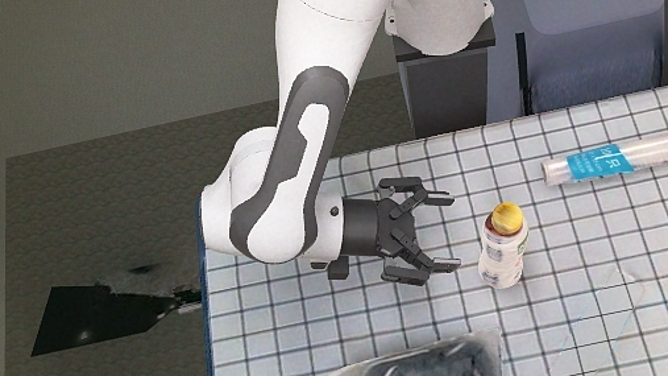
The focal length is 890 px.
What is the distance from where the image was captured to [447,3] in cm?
138.3

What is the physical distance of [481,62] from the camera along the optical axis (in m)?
1.522

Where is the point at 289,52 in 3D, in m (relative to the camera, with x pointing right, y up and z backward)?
(-0.046, 0.139, -0.907)

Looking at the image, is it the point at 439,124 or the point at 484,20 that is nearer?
the point at 484,20

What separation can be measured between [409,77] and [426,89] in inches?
2.22

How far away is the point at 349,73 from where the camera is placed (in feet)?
2.997

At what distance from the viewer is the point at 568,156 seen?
1.371 metres

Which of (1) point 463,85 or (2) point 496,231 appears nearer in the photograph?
(2) point 496,231

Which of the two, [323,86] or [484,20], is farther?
[484,20]

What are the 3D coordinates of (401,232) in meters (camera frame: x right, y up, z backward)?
(0.087, -0.058, -1.152)

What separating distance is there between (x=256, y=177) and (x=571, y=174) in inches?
22.05

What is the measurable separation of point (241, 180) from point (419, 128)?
74.6 cm

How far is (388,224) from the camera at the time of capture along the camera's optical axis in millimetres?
1163

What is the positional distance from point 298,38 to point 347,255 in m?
0.353

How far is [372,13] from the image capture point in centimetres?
89.3

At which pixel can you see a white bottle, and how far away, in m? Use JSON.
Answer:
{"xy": [492, 269], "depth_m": 1.266}

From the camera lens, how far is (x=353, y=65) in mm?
915

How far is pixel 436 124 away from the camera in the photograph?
67.04 inches
